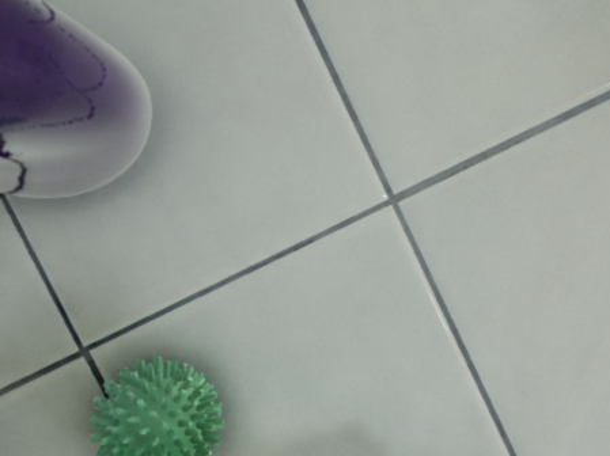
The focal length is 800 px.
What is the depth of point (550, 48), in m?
0.247
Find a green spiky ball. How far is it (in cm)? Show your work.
Location: (155, 424)
Opposite edges: (91, 422), (224, 422)
Size in pixels = 224 - 91 = 133 px
Physical size ≈ 4.0 cm
Depth = focal length × physical size / size in pixels = 800 × 4.0 / 133 = 24.1 cm
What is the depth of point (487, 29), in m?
0.247
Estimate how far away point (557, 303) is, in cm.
25.6
